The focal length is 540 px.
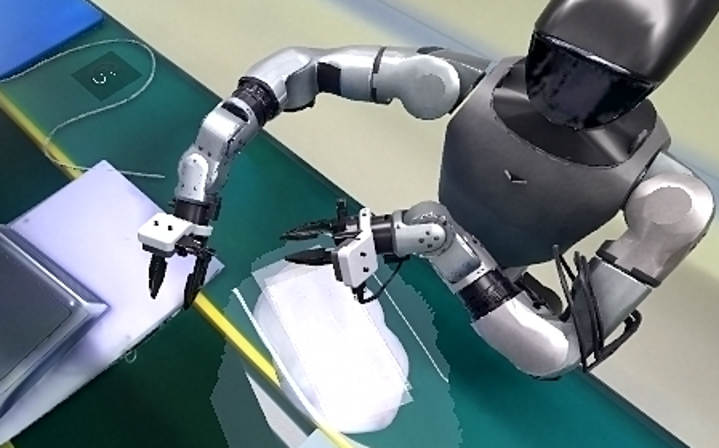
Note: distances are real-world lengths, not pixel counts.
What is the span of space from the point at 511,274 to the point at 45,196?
0.82 meters

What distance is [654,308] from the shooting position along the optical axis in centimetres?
186.2

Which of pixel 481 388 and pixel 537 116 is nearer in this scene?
pixel 537 116

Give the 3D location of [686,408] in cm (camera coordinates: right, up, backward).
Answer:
(83.1, -51.7, -167.4)

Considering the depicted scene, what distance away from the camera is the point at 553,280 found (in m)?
1.88

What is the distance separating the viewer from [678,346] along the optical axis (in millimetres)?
1791

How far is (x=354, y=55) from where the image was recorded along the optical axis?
0.73m

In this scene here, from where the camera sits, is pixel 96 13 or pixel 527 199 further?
pixel 96 13

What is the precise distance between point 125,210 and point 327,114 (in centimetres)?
139.6

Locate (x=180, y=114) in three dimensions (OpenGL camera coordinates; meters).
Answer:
(-0.367, 0.216, -1.072)

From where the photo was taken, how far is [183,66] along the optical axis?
2.32 metres

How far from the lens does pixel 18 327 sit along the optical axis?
0.68 meters

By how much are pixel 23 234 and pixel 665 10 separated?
0.89 m

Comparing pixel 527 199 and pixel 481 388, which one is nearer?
pixel 527 199

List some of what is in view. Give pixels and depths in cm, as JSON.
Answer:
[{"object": "blue slab", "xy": [4, 23], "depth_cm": 117.0}, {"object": "translucent plastic bag", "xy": [324, 338], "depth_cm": 79.4}, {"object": "white board", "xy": [64, 231], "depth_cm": 86.5}]

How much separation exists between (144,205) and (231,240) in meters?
0.17

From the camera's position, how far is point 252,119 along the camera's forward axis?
69.0 cm

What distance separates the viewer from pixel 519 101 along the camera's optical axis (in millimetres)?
671
